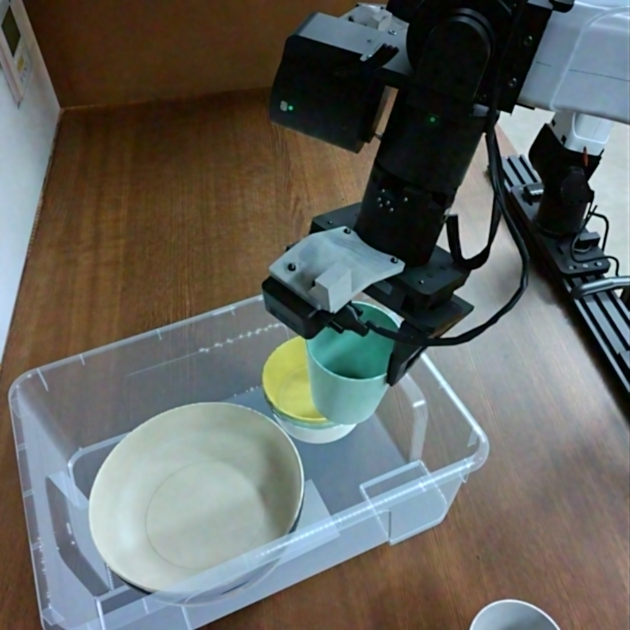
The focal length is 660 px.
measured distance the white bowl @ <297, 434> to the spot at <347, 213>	30.9 centimeters
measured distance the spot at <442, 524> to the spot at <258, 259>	46.2 centimeters
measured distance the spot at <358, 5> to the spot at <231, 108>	61.0 centimeters
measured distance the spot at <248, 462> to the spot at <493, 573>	26.4 centimeters
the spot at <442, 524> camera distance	66.8 centimeters
